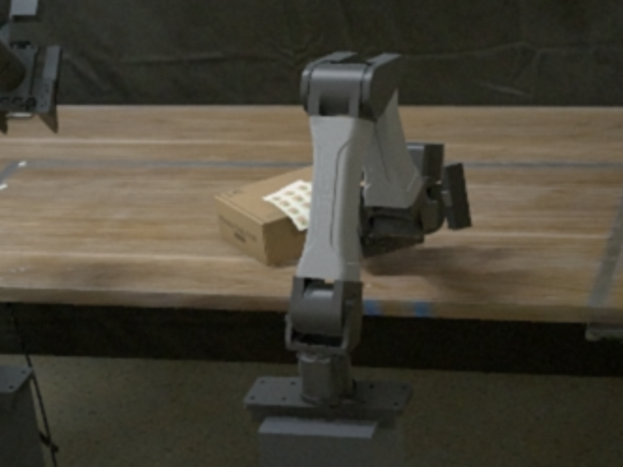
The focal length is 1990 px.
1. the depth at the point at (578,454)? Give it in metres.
Approximately 3.96 m.
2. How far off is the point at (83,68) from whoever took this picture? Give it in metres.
The camera is 3.56 m from the point at (83,68).
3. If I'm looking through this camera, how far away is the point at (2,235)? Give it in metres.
Depth: 3.02 m.
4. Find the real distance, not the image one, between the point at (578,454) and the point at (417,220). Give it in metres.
Roughly 1.52 m.
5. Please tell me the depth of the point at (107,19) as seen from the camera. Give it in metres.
Approximately 3.49 m.
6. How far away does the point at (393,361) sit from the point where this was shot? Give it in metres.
I'd estimate 3.57 m.
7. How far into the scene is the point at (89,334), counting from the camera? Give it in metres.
The camera is 3.73 m from the point at (89,334).
